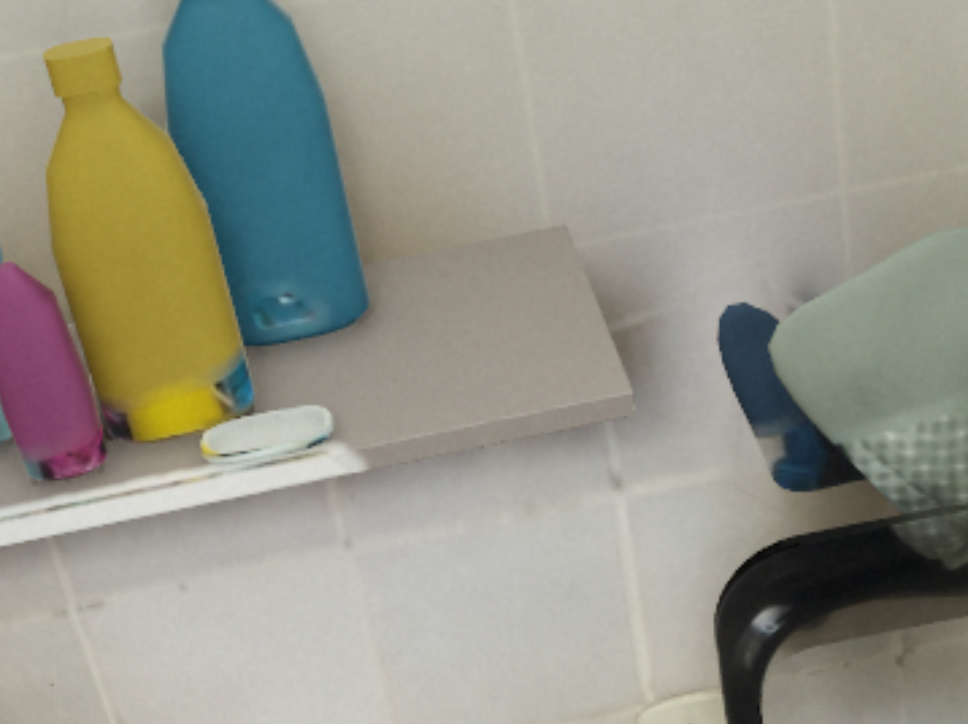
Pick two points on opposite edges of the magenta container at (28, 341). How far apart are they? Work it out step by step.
Real span ≈ 13.5 cm
Edge pixels: (2, 265), (73, 478)
Span in the image = √((73 - 2)² + (478 - 265)²) = 225 px
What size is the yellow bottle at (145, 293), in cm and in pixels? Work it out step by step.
Real span ≈ 24.1 cm
Edge pixels: (79, 41), (184, 437)
Span in the image = √((184 - 79)² + (437 - 41)²) = 410 px
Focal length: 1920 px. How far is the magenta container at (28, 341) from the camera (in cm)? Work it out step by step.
Distance = focal length · real span / span in the image = 1920 · 13.5 / 225 = 115.2 cm
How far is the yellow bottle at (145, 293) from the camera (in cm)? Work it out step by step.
Distance = focal length · real span / span in the image = 1920 · 24.1 / 410 = 112.9 cm
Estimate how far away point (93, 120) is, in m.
1.07
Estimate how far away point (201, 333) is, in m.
1.13
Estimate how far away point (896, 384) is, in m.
1.13
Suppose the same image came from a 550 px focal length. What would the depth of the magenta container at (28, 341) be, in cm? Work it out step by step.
Distance = focal length · real span / span in the image = 550 · 13.5 / 225 = 33.0 cm
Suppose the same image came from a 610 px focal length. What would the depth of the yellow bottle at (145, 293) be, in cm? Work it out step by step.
Distance = focal length · real span / span in the image = 610 · 24.1 / 410 = 35.9 cm
